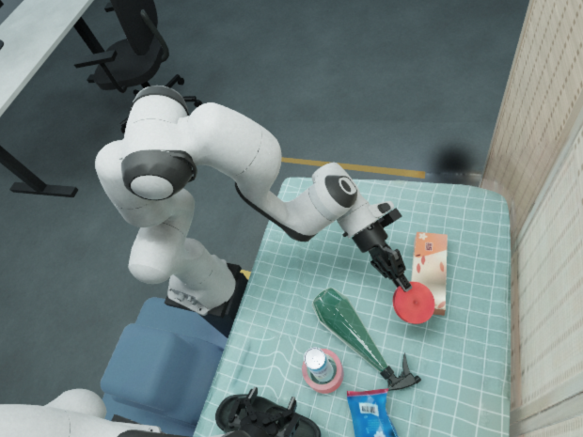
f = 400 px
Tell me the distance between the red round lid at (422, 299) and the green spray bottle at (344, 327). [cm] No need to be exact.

The estimated distance from the green spray bottle at (344, 327) to the red round lid at (422, 299) is 21 cm.

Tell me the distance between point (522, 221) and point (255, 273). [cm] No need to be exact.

The estimated distance from point (255, 273) to point (522, 221) is 77 cm.

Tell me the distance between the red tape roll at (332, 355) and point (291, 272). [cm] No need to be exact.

The estimated distance from point (291, 272) to the red tape roll at (332, 355) is 29 cm.

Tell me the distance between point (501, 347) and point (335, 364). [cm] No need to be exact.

The estimated distance from point (335, 364) to point (501, 347) is 41 cm.

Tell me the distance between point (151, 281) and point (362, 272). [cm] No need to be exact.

The estimated distance from point (362, 272) to point (151, 281) is 59 cm.

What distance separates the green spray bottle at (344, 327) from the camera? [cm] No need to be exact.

Measured from the camera, the green spray bottle at (344, 327) is 102 cm away.

